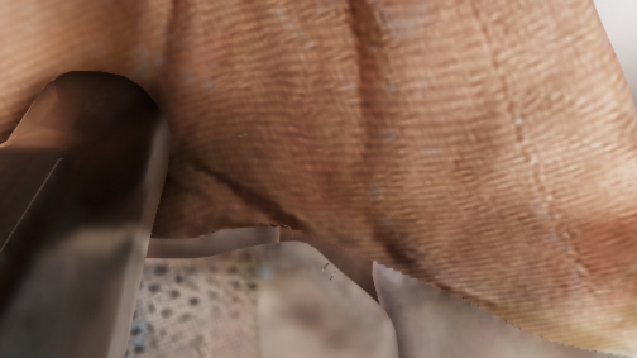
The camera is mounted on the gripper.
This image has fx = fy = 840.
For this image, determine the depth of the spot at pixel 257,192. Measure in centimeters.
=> 10 cm
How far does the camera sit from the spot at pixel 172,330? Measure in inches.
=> 5 in
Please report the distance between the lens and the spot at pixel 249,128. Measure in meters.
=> 0.10 m
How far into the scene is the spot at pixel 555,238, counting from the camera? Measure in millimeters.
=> 95 mm
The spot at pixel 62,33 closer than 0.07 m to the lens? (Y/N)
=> N
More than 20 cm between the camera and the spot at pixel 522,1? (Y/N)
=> N
